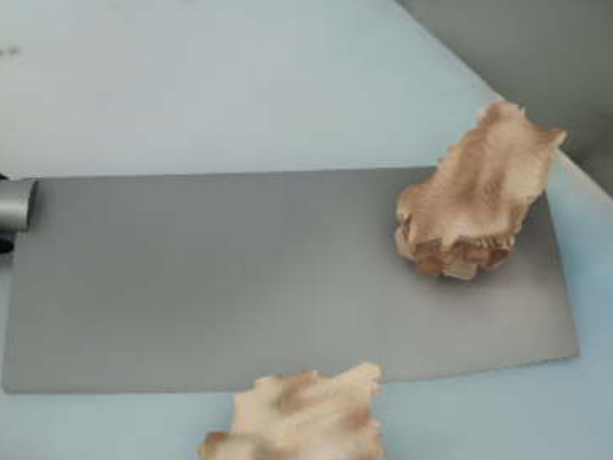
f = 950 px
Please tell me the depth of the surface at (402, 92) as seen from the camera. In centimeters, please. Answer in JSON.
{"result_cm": 43.0}

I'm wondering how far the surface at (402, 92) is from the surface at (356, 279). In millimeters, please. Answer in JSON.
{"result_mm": 119}

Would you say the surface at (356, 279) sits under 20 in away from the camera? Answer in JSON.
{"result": true}

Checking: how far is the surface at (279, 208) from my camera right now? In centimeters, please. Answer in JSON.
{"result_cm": 36.1}

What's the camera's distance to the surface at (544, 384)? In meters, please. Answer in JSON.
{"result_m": 0.327}

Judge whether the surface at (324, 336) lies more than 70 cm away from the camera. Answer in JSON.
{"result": false}

